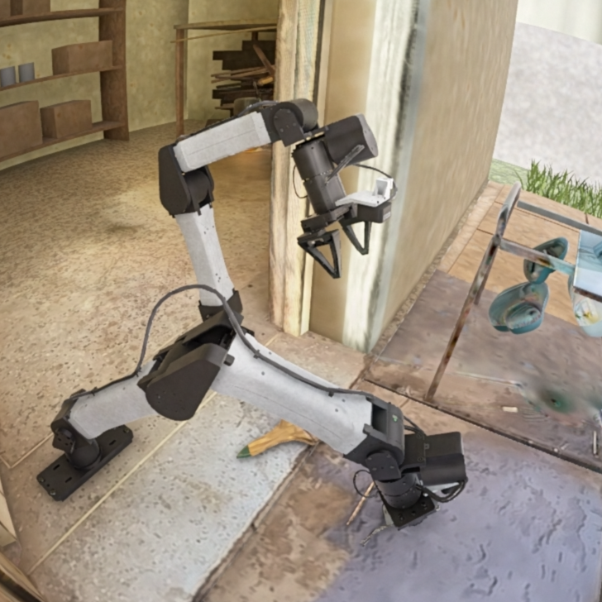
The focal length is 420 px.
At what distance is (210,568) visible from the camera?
0.54 meters

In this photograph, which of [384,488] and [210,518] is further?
[210,518]

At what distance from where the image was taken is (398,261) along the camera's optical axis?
966 mm

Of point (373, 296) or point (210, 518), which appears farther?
point (373, 296)

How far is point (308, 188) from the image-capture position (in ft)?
2.09

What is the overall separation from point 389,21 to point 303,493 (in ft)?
2.72

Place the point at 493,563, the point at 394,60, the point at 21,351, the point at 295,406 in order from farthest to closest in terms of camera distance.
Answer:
the point at 21,351 > the point at 394,60 > the point at 493,563 > the point at 295,406

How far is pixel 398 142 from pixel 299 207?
0.795 feet

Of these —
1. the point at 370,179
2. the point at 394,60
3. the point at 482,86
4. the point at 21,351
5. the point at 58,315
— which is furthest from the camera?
the point at 482,86

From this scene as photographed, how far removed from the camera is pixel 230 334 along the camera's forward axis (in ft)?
1.59

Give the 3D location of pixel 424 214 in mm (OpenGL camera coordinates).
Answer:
(323, 229, -1068)

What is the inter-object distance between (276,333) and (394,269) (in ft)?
1.05

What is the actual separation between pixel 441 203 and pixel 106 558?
1.24 metres

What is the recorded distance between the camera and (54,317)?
1025 mm

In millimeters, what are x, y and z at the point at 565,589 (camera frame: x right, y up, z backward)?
(443, -475, -494)

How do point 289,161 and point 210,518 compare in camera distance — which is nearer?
point 210,518

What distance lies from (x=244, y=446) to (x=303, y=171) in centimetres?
48.7

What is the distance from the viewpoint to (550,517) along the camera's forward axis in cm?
61.9

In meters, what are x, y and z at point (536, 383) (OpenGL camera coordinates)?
(0.587, -0.199, -0.933)

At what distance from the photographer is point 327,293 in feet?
3.16

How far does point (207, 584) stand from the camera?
51.3cm

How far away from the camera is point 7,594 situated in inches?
13.91

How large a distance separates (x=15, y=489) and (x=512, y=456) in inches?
37.85
